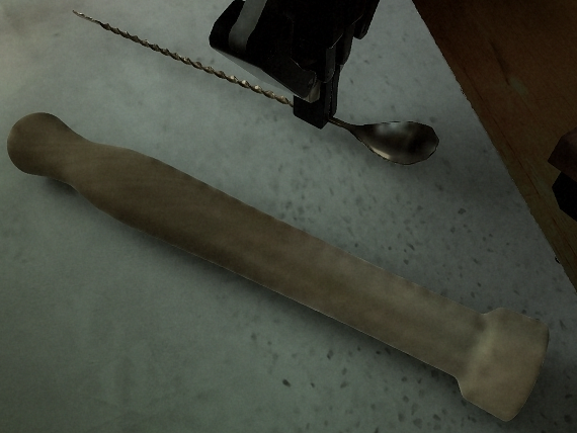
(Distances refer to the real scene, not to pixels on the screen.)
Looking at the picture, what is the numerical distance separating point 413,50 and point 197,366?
0.273m

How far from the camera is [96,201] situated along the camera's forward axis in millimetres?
246

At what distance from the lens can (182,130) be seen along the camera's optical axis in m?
0.311

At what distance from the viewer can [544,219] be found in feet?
4.425

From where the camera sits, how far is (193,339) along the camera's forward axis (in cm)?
22.3

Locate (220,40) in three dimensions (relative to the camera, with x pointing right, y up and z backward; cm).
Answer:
(-2.7, 7.1, -18.9)

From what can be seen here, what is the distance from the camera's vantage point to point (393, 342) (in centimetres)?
19.4

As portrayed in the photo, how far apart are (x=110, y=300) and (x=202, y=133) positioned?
126 mm

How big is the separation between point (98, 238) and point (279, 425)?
143 millimetres

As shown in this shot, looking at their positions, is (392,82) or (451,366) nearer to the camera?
(451,366)

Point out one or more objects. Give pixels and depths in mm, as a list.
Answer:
- wooden pounder (124, 189): 234 mm
- bar spoon (375, 137): 273 mm

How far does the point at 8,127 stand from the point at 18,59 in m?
0.081

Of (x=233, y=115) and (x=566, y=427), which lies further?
(x=233, y=115)

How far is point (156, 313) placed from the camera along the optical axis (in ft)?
0.763

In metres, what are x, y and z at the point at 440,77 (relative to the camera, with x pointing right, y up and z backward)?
(0.107, 0.098, -0.330)

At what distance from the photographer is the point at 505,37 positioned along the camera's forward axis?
1.880 meters

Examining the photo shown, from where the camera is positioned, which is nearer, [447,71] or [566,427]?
[566,427]

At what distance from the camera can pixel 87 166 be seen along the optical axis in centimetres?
24.5
